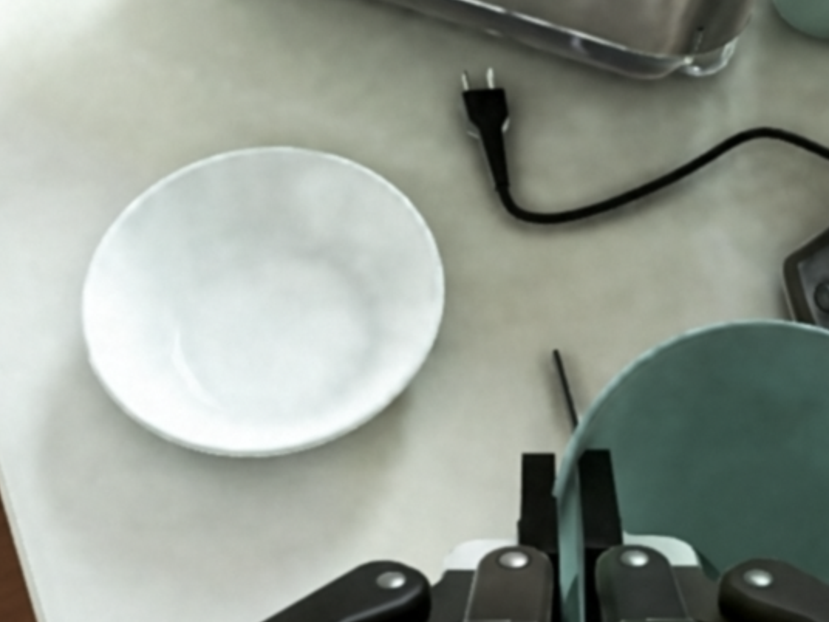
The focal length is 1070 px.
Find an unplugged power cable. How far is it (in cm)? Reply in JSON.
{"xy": [489, 112], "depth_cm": 51.6}
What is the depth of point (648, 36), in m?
0.480
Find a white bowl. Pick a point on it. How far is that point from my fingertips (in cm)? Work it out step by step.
Where the fingertips would meet: at (566, 506), depth ≈ 21.2 cm
White bowl: at (212, 311), depth ≈ 44.3 cm
Forward = object depth - fingertip depth = 44.3 - 21.2 = 23.1 cm
Right of the fingertips ≈ -14.0 cm
Down from the fingertips ≈ -0.4 cm
Total distance = √(forward² + right² + down²) = √(23.1² + (-14.0)² + (-0.4)²) = 27.0 cm
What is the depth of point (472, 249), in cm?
48.5
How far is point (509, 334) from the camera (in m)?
0.461
